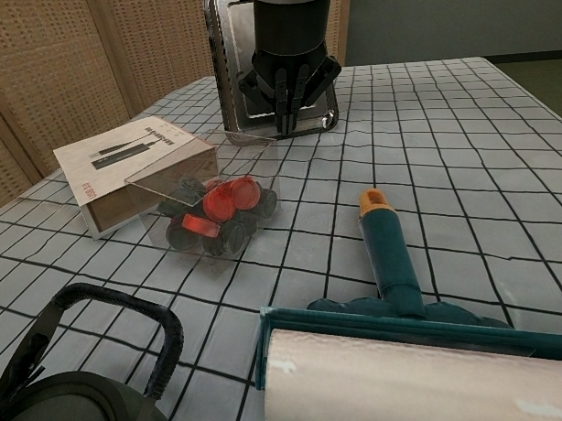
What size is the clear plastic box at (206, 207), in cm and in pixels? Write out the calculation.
Real size ~ 13.9 cm
Edge pixels: (151, 240), (279, 165)
Apparent size = sqrt((279 - 151)**2 + (240 - 165)**2) = 148 px
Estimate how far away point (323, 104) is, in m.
0.42
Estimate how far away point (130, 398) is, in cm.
12.8
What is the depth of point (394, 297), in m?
0.17
